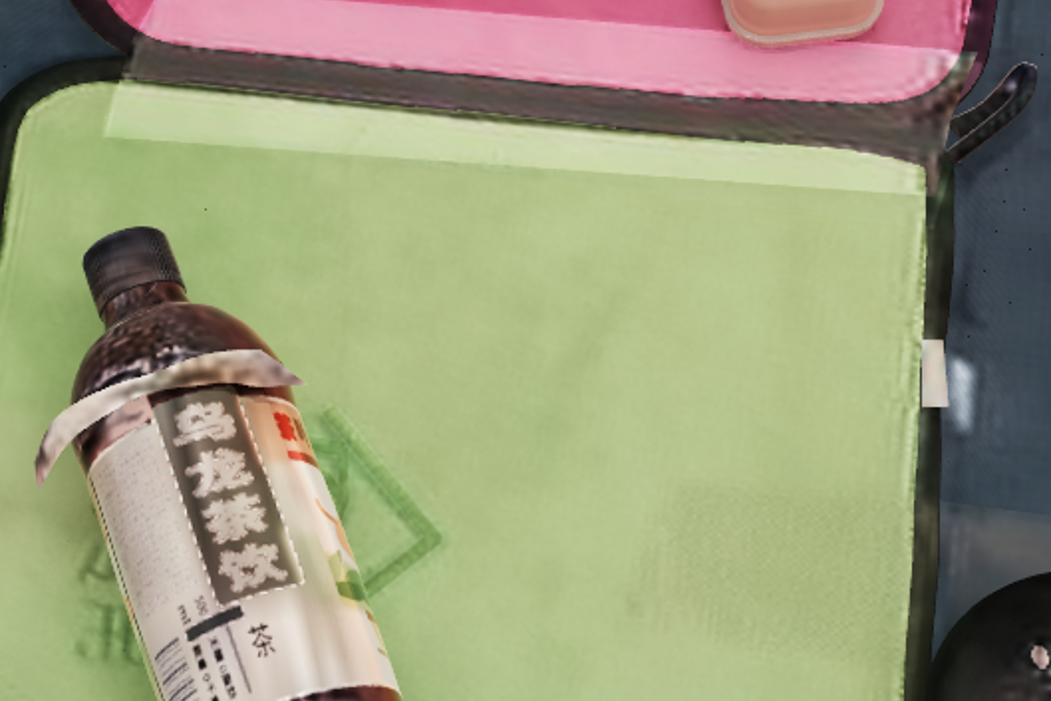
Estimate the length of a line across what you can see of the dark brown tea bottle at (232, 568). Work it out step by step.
Physical span ≈ 6.7 cm
Endpoints: (129, 618), (339, 518)
Apparent span = √((339 - 129)² + (618 - 518)²) = 233 px
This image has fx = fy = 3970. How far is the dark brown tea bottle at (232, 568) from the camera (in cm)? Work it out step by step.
Distance from the camera = focal length · physical span / apparent span = 3970 · 6.7 / 233 = 114.2 cm
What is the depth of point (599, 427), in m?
1.204
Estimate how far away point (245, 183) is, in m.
1.235
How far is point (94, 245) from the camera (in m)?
1.180
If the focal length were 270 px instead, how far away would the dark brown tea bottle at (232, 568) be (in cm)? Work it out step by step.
Distance from the camera = focal length · physical span / apparent span = 270 · 6.7 / 233 = 7.8 cm
